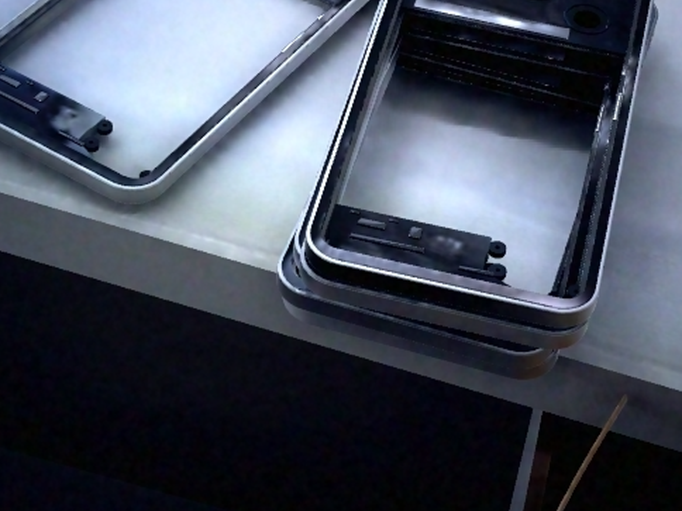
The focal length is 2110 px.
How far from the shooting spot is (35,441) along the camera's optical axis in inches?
59.98

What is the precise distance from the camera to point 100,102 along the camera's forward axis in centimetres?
65.8

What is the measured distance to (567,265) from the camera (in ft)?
1.95

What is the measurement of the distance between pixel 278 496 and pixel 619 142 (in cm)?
93.3

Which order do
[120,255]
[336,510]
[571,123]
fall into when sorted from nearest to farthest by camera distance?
[120,255], [571,123], [336,510]

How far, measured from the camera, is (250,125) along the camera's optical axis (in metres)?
0.66

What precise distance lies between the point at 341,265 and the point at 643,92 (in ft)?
0.55

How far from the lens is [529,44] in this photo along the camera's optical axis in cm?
65.5

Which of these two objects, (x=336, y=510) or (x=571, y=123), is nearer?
(x=571, y=123)

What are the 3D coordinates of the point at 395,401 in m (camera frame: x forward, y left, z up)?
(1.580, -0.041, -0.110)

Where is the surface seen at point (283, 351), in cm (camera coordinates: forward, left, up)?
(160.7, 4.3, -7.3)

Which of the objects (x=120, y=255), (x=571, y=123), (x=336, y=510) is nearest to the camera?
(x=120, y=255)

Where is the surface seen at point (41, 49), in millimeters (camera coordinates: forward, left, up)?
(673, 95, 66)

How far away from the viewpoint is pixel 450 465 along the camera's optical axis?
60.70 inches

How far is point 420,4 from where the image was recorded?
0.65m

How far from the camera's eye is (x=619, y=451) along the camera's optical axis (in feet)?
2.62

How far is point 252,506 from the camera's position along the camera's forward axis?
59.03 inches

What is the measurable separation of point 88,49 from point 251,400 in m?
0.91

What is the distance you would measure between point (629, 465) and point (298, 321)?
0.23 m

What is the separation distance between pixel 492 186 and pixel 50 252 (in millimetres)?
136

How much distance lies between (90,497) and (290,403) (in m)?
0.17

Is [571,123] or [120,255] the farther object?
[571,123]

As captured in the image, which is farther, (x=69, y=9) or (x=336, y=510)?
(x=336, y=510)
